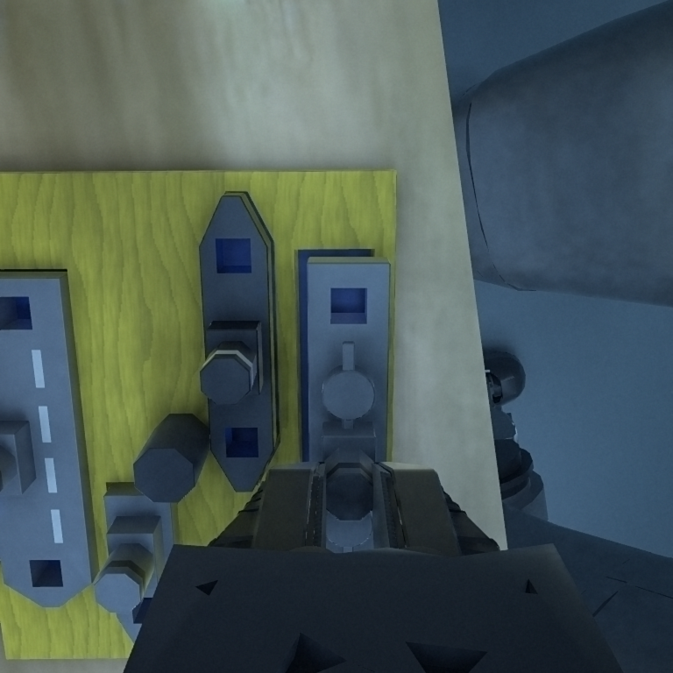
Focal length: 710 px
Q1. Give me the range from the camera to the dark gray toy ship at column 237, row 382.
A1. Approx. 14.1 centimetres

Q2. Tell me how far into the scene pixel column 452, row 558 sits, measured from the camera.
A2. Approx. 6.1 centimetres

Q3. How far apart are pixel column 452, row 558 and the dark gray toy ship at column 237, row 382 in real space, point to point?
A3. Approx. 8.6 centimetres

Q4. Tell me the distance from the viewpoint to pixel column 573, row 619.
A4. Approx. 5.5 centimetres

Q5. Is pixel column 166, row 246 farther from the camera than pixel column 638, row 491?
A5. No

